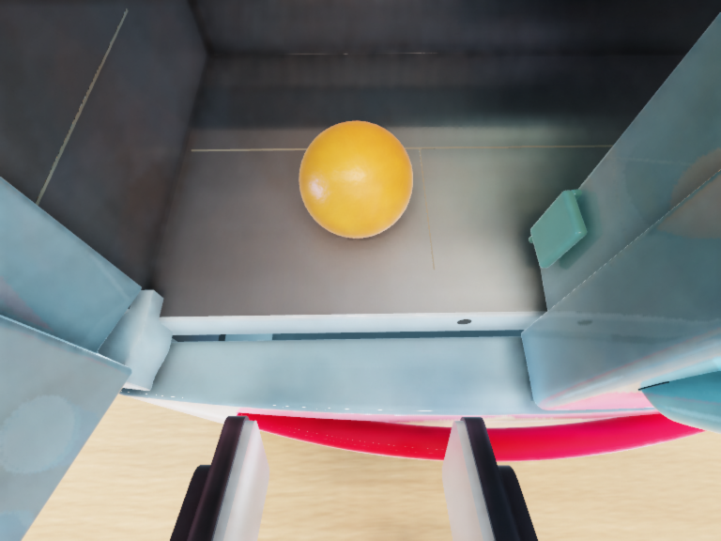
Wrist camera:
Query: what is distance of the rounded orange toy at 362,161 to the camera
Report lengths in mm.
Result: 141
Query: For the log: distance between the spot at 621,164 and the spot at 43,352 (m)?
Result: 0.177
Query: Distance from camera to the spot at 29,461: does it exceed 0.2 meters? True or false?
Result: False.
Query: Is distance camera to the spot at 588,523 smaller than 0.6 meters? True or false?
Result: True.
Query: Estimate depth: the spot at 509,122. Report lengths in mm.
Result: 218
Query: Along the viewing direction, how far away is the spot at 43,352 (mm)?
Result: 105
